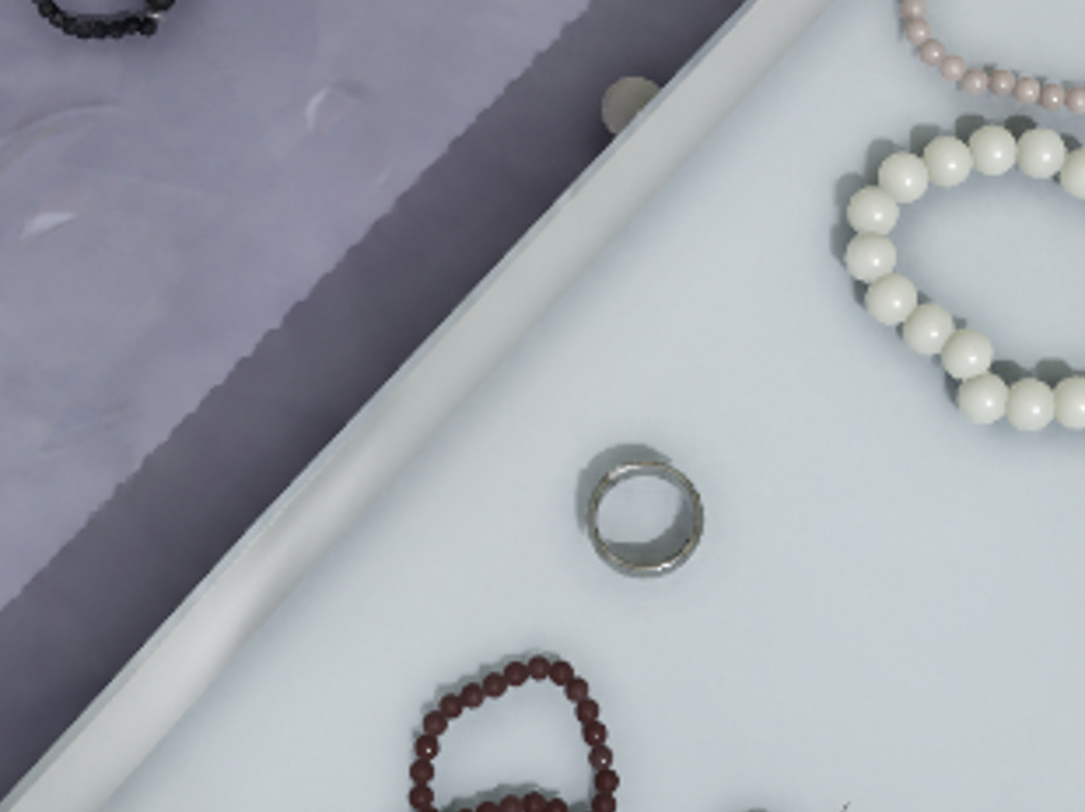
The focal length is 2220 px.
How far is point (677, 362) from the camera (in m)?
0.436
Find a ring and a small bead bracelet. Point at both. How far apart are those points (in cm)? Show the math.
Ring: pixel (593, 530), depth ≈ 41.6 cm
Small bead bracelet: pixel (946, 64), depth ≈ 45.5 cm
Difference across the image ≈ 11.4 cm
Depth difference = 45.5 − 41.6 = 3.9 cm
Total distance = √(difference across the image² + depth difference²) = √(11.4² + 3.9²) = 12.0 cm
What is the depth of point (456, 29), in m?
0.461
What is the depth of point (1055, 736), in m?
0.414
